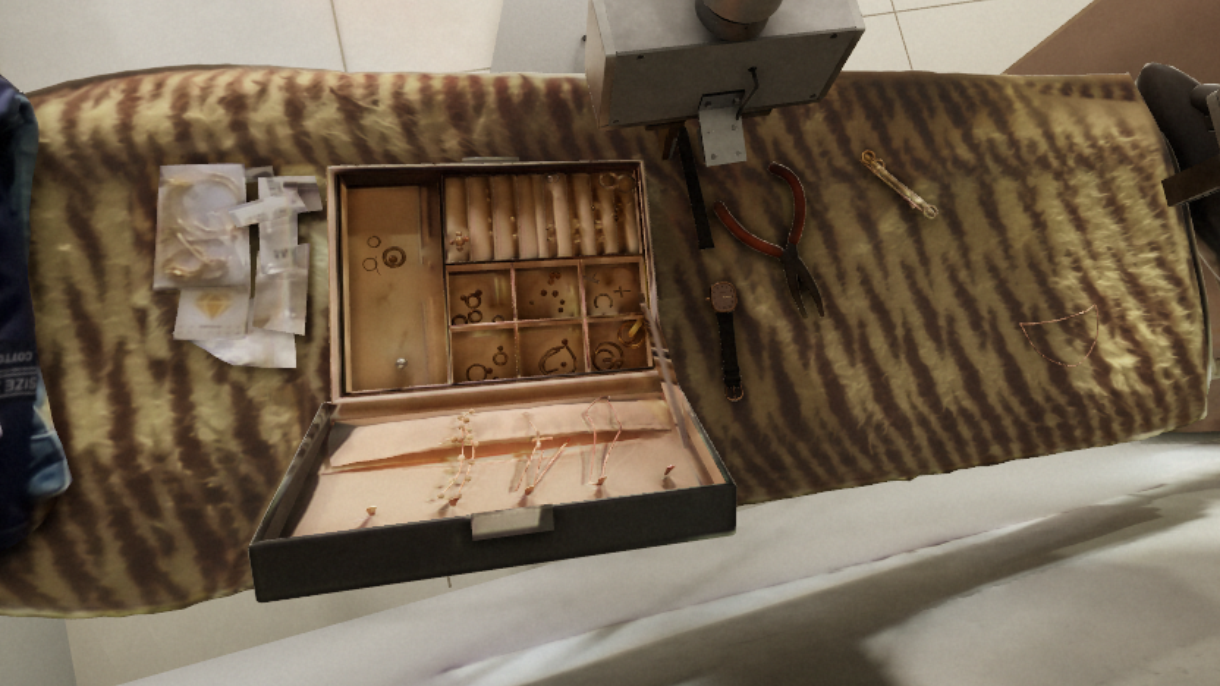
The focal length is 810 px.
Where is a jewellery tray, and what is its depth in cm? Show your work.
Pixel: (386, 327)
Edges: (340, 286), (648, 276)
Span in pixels = √((648 − 340)² + (286 − 276)²) = 308 px
Real span ≈ 19.6 cm
Distance = focal length × real span / span in pixels = 810 × 19.6 / 308 = 51.5 cm
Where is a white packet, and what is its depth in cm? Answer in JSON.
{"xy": [269, 349], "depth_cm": 51.8}
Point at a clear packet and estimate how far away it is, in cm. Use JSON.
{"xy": [270, 310], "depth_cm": 52.0}
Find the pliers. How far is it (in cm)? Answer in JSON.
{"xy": [794, 270], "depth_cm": 61.0}
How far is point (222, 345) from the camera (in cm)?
51.2
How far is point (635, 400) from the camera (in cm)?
50.3
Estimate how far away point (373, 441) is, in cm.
43.9
